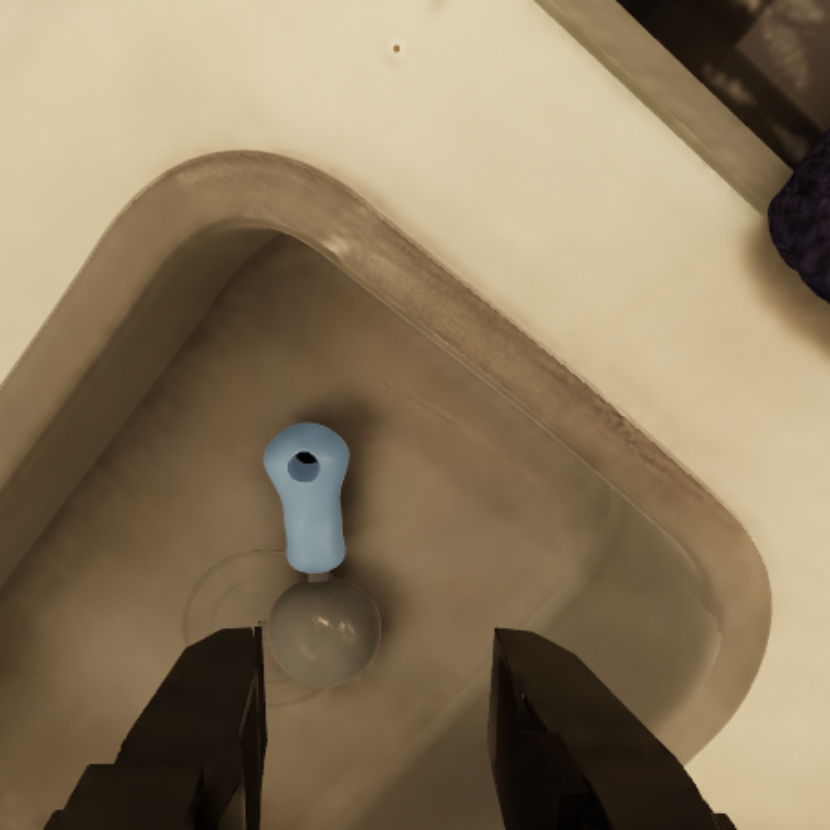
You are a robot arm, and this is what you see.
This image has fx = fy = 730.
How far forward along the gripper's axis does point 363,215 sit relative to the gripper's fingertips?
Estimated 4 cm.

